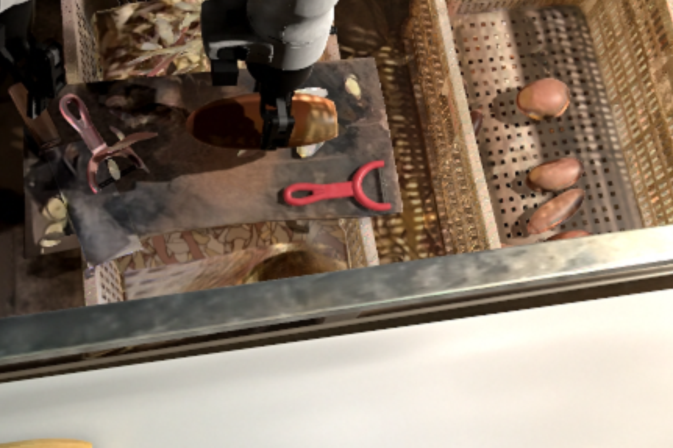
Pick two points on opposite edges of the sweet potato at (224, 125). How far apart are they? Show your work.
Real size ≈ 6.0 cm
Edges: (224, 98), (224, 148)
Apparent size = 148 - 98 = 50 px
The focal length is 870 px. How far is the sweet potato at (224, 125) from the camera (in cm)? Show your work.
Depth = focal length * real size / apparent size = 870 * 6.0 / 50 = 104.4 cm
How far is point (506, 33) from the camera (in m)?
1.555
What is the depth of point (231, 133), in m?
1.024
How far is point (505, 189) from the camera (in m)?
1.464
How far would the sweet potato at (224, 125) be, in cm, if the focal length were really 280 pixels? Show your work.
Depth = focal length * real size / apparent size = 280 * 6.0 / 50 = 33.6 cm
